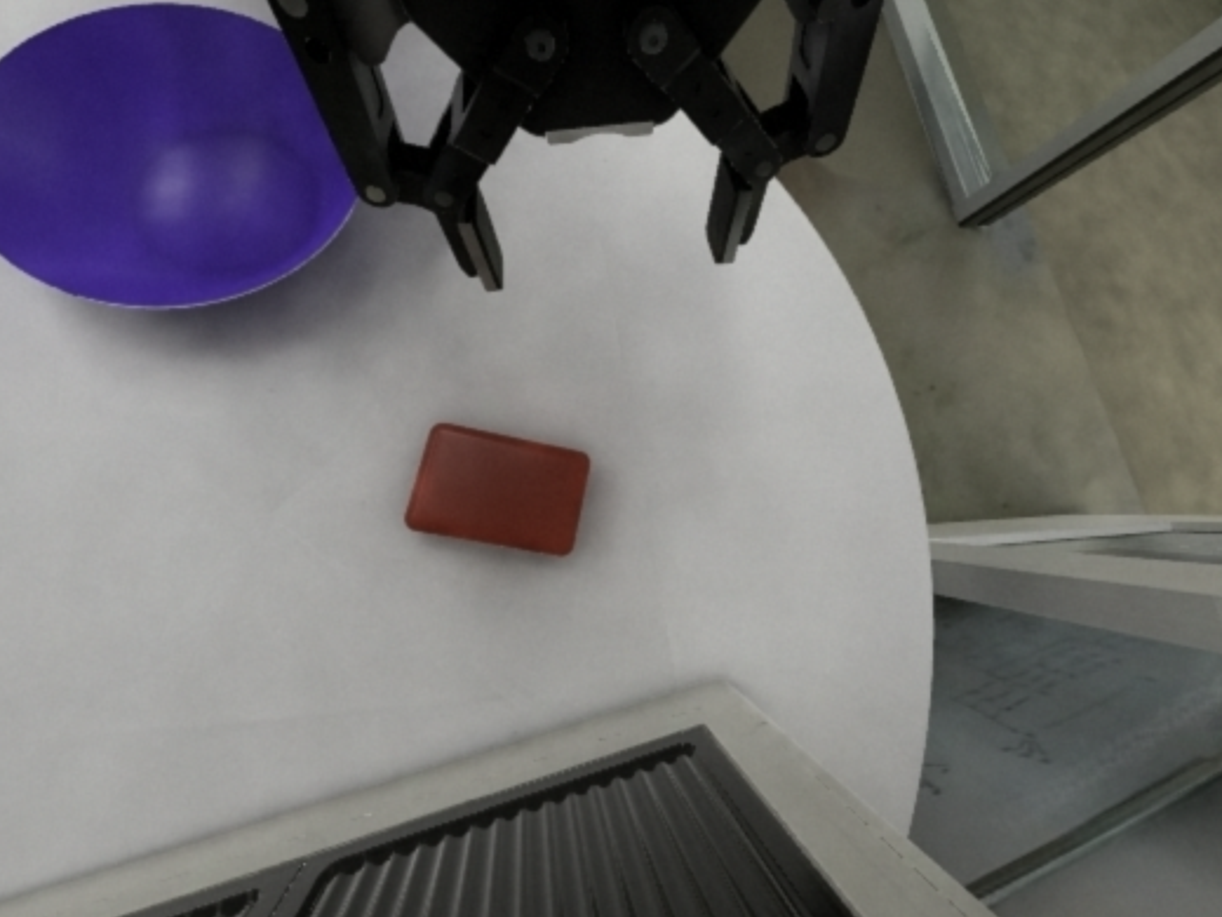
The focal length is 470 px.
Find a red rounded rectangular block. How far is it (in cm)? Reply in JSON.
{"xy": [454, 466], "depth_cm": 27.5}
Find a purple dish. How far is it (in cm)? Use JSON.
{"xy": [186, 196], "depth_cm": 31.3}
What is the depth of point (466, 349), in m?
0.328
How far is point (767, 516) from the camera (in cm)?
34.2
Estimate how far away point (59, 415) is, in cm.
27.5
